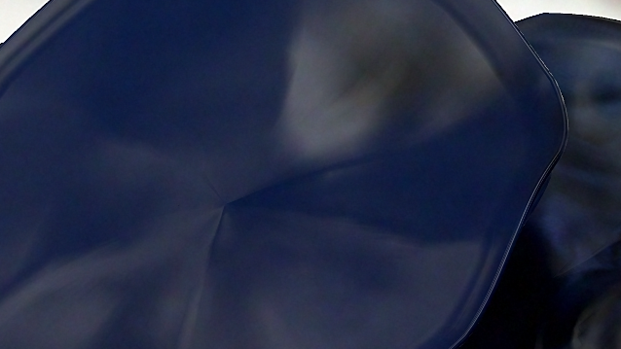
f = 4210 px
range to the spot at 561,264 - 8 feet
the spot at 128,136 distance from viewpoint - 8 feet
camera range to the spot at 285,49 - 8 feet
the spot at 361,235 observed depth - 8 feet
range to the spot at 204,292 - 8 feet
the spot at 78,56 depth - 8 feet
